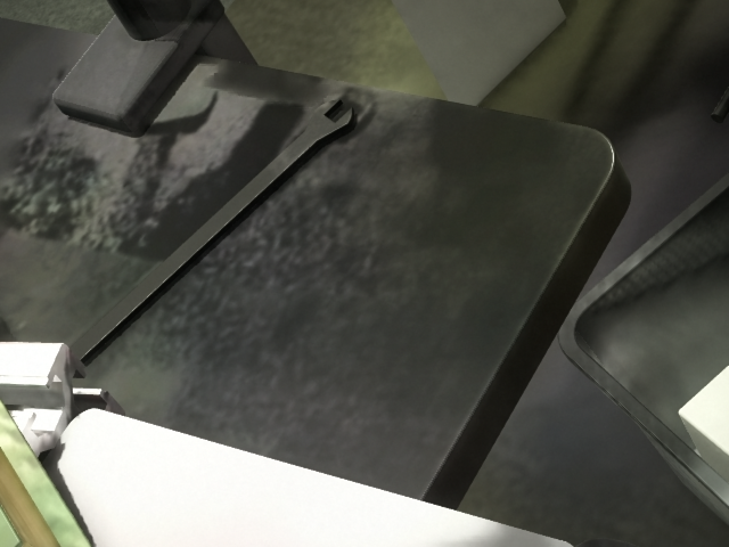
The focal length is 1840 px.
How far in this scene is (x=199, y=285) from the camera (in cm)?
60.8

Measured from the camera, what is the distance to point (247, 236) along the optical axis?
2.010ft

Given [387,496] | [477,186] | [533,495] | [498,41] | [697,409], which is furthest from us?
[498,41]

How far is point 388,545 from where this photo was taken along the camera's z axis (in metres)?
0.433

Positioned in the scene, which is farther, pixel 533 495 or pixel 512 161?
pixel 533 495

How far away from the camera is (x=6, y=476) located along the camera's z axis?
1.638 ft

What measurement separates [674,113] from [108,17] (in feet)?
2.536

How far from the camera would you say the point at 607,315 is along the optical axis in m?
1.386

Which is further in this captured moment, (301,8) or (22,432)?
(301,8)

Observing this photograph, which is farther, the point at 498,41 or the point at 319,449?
the point at 498,41

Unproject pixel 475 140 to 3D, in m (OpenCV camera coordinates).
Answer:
(0.036, -0.043, 0.597)

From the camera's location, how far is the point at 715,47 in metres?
1.773

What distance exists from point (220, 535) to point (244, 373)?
11.2 cm

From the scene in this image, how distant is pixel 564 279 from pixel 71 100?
0.712 ft

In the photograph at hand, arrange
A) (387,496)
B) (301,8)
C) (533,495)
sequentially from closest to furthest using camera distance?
(387,496), (533,495), (301,8)

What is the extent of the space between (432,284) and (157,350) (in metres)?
0.096

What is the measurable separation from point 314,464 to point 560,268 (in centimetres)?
9.4

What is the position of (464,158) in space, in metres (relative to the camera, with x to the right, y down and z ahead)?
(0.032, -0.037, 0.594)

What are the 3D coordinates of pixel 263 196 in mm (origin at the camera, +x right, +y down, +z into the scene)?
(-34, -26, 620)

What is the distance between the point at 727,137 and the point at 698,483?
1.402 feet

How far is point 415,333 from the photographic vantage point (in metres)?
0.558

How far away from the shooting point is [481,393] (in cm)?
53.4

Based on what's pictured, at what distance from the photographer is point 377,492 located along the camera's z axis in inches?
17.59
